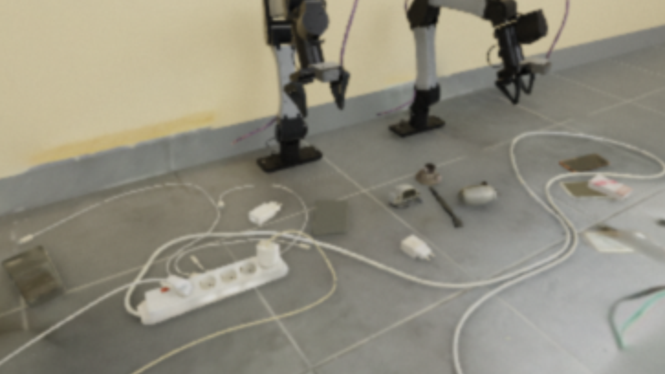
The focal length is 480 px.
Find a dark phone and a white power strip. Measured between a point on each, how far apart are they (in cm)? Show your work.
Dark phone: pixel (39, 288), depth: about 100.6 cm
White power strip: pixel (237, 277), depth: about 102.6 cm
Offset across the image: about 41.6 cm
Depth offset = 102.6 - 100.6 = 2.0 cm
Straight-line distance = sqrt(offset across the image^2 + depth offset^2) = sqrt(41.6^2 + 2.0^2) = 41.6 cm
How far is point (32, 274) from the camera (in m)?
1.042
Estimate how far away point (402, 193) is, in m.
1.291
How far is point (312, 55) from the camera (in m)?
1.045
